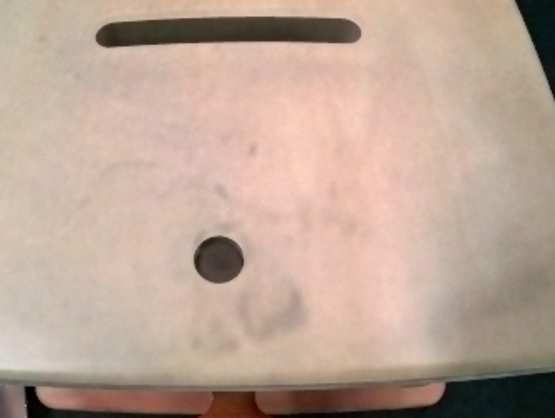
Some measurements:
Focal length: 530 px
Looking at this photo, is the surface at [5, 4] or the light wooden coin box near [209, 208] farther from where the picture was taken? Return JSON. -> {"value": "surface at [5, 4]"}
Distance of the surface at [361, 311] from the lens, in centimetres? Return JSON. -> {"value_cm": 8.8}
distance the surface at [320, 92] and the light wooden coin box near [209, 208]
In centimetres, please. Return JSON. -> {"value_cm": 3.4}
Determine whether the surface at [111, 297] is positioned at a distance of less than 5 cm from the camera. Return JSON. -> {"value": false}
